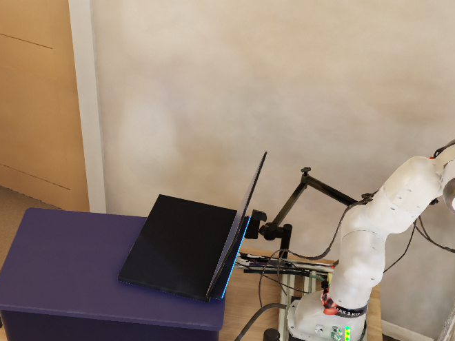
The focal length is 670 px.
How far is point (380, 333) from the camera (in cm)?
199.5
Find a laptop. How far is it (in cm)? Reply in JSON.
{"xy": [177, 250], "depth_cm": 191.7}
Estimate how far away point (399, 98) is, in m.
2.31
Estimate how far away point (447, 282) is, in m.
2.69
